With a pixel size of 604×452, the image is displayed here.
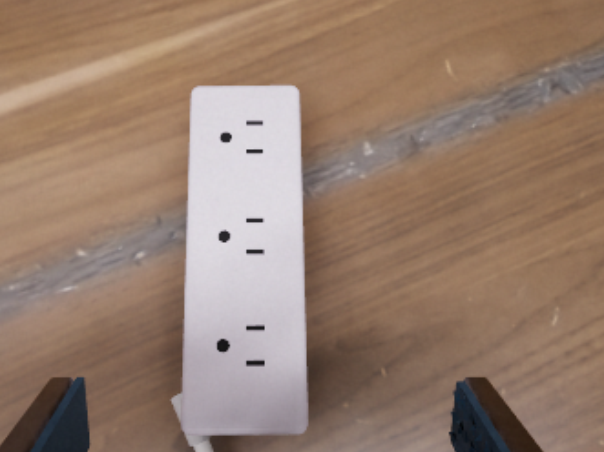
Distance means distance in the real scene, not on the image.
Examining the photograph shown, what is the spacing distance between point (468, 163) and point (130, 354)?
185 mm

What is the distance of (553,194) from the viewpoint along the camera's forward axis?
11.54 inches

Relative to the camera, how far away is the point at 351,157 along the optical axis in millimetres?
292

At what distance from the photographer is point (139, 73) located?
29.9 cm

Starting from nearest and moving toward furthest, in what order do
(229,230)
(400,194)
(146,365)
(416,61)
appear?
1. (229,230)
2. (146,365)
3. (400,194)
4. (416,61)

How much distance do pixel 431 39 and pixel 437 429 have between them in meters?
0.194

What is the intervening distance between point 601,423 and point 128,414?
20.6cm

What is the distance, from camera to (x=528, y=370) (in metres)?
0.270

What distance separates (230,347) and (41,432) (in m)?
0.098

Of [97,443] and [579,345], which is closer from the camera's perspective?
[97,443]

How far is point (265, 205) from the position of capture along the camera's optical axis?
23.5 cm

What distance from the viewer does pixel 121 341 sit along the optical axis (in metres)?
0.262

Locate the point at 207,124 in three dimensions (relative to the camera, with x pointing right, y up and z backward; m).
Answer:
(-0.040, 0.042, -0.243)

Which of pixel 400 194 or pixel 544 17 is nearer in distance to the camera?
pixel 400 194

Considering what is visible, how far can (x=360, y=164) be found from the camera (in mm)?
292

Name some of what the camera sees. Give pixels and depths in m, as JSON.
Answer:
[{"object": "white power strip", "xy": [267, 290], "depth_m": 0.226}]

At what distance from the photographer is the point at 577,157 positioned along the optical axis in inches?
11.77

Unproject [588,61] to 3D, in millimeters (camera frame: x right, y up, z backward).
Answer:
(148, 86, -314)
